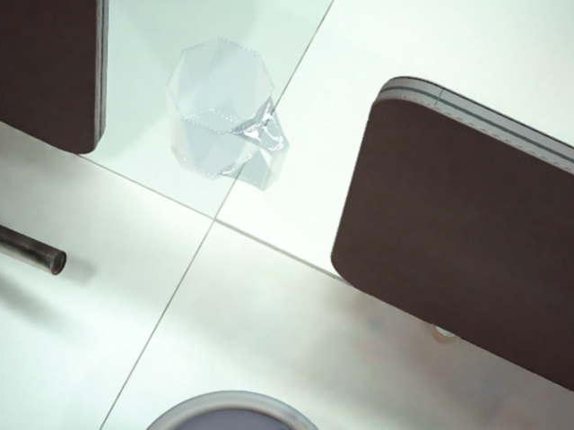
Operator: whether the spot at (484, 227) is farther from the viewer than the clear plastic cup seen at (235, 108)
Robot: no
Operator: What depth would a depth sensor at the camera report for the spot at (345, 177)? Use feet.
Robot: Approximately 5.7 feet.
Operator: What is the distance between the camera and the metal handled utensil seen at (15, 246)? Use feet.
Robot: Estimated at 5.3 feet.
Operator: If I drew a straight line from the spot at (345, 177) to the metal handled utensil seen at (15, 246), how long would it be? Use feet.
Robot: Best guess: 0.9 feet.
Operator: How long would a straight line from the clear plastic cup seen at (235, 108) to the spot at (567, 162) be? Use feet.
Robot: Straight line: 1.4 feet.
Operator: In this picture, how far from the camera is the spot at (288, 245)? Use feet.
Robot: Looks like 5.6 feet.
Operator: What distance is there between the spot at (548, 426) and the spot at (360, 179)? Use feet.
Robot: ~0.9 feet
Operator: The spot at (548, 426) is it farther from camera than the spot at (567, 162)?
Robot: yes
